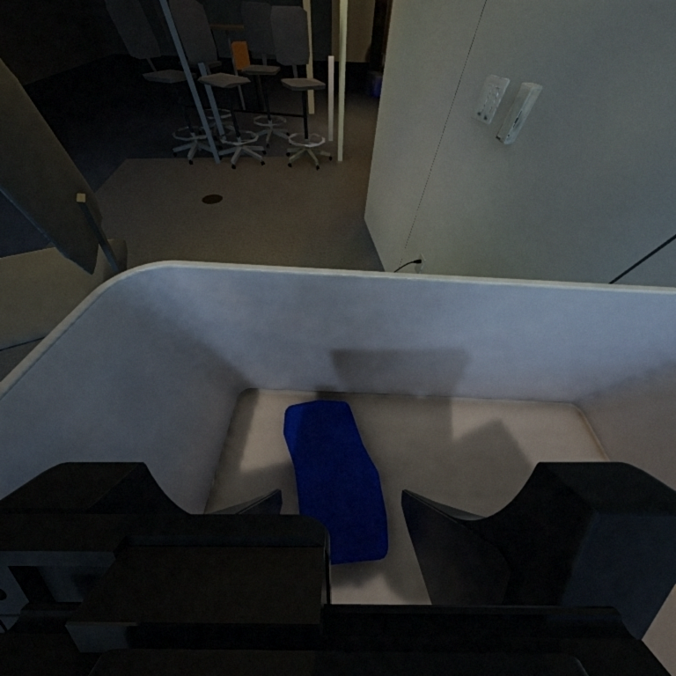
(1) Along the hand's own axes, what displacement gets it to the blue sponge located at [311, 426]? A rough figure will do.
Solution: Left: 0.03 meters; up: 0.01 meters; forward: 0.06 meters
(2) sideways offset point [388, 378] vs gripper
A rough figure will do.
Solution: Right: 0.04 meters
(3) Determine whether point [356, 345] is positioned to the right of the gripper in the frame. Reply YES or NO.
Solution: YES
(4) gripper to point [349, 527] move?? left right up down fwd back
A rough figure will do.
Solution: Right: 0.01 meters; down: 0.03 meters; forward: 0.01 meters
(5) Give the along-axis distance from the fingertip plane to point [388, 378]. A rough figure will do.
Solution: ~0.08 meters
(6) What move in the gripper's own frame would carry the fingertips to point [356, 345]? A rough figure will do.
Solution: Right: 0.01 meters; up: 0.08 meters; forward: 0.05 meters
